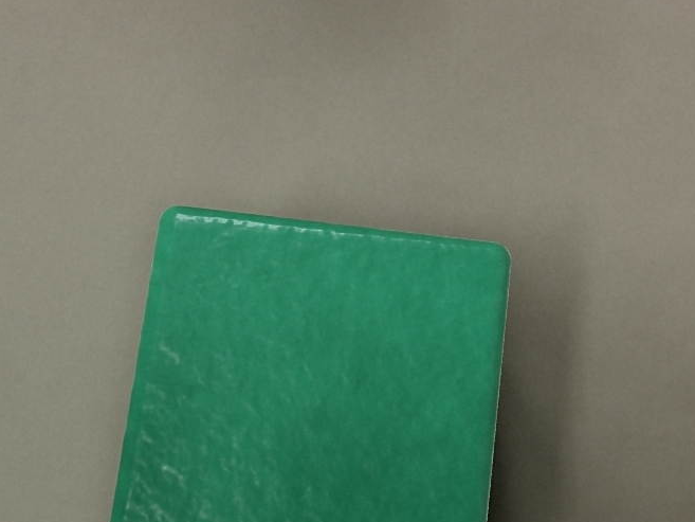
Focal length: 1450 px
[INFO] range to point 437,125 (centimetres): 25.5
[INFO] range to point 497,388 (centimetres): 19.2
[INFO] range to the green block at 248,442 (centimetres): 18.9
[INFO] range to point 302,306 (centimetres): 19.4
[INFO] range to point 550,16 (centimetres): 26.1
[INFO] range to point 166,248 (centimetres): 19.7
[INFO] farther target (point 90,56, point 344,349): point 90,56
